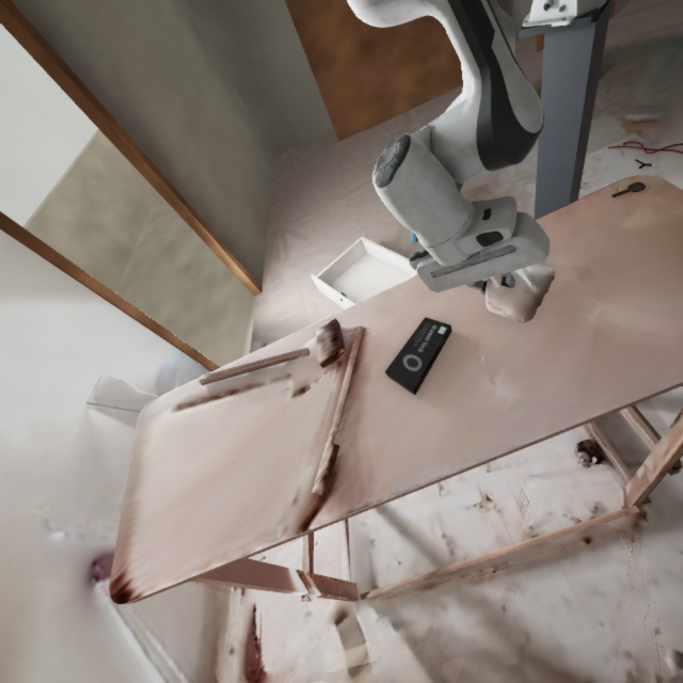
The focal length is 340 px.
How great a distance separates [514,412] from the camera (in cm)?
53.8

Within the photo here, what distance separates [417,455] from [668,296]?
0.47m

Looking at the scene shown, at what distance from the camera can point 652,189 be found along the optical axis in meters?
0.65

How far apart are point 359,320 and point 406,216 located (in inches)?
12.61

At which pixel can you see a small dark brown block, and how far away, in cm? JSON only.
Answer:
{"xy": [331, 348], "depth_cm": 71.5}

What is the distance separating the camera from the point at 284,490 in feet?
2.03

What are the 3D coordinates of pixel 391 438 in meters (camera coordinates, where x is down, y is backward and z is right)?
(0.166, -0.593, 0.085)

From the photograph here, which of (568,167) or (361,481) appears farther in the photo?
(568,167)

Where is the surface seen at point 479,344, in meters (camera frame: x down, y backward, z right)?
(0.005, -0.621, 0.249)

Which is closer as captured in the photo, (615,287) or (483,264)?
(483,264)

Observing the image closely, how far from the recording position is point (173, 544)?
64.7 centimetres

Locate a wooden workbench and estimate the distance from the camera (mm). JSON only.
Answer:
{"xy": [240, 489], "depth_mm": 654}

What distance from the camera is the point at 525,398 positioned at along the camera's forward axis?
0.54 metres

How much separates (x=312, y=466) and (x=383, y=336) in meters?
0.29

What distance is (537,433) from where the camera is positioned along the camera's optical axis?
51.1 cm

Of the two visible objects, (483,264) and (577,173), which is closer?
(483,264)

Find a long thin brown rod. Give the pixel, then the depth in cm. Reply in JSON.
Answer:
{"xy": [332, 456], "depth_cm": 59.5}

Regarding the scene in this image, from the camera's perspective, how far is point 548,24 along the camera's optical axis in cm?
107.2

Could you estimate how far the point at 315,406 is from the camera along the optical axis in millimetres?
687

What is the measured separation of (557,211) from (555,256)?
123 mm
